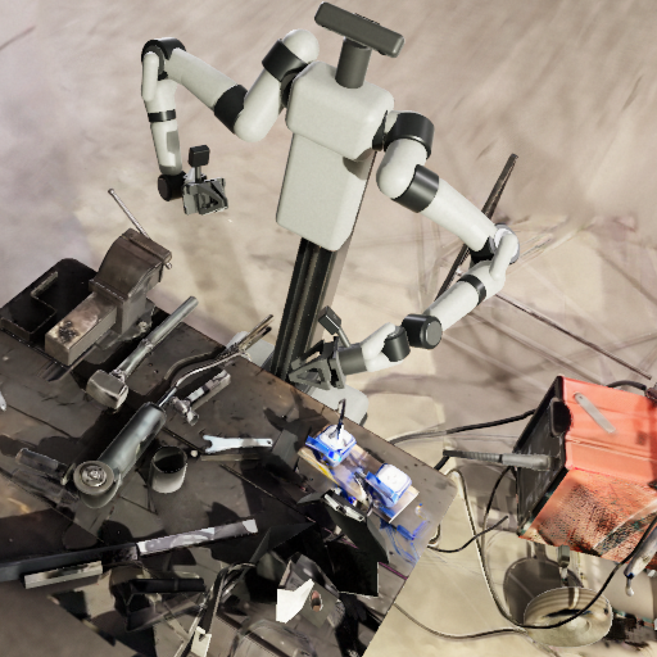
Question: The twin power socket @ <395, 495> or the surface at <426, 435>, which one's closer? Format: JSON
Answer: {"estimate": "twin power socket @ <395, 495>"}

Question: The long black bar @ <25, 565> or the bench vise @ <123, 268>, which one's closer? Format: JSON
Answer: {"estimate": "long black bar"}

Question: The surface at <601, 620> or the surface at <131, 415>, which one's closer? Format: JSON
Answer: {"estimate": "surface at <131, 415>"}

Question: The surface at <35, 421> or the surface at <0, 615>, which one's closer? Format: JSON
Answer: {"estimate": "surface at <0, 615>"}

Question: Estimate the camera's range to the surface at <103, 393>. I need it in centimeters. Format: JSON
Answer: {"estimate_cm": 183}

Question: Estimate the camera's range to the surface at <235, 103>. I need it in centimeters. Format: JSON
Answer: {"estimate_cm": 196}

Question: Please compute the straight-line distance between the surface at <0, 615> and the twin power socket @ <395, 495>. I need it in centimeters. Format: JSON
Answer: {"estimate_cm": 71}

